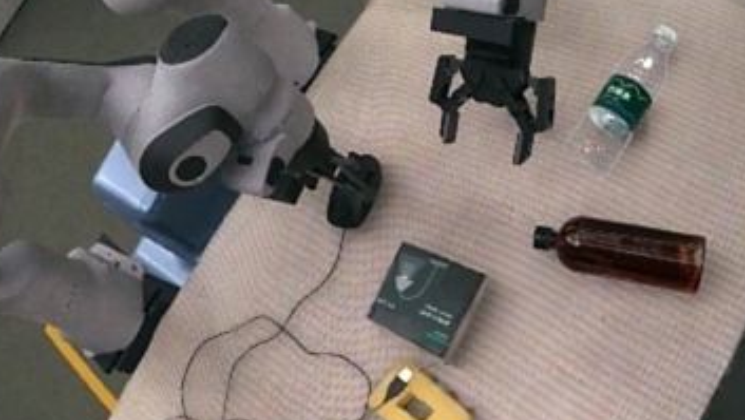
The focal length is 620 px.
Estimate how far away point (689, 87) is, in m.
0.696
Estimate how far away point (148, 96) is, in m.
0.547
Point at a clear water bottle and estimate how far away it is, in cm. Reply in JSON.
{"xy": [598, 136], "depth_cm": 66.2}
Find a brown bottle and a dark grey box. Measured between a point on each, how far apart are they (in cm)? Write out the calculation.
Brown bottle: pixel (598, 258), depth ≈ 62.8 cm
Dark grey box: pixel (414, 315), depth ≈ 68.5 cm
Gap in the image plane ≈ 20.3 cm
Depth gap = 68.5 - 62.8 = 5.7 cm
Distance = √(gap in the image plane² + depth gap²) = √(20.3² + 5.7²) = 21.1 cm
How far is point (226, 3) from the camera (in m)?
0.776
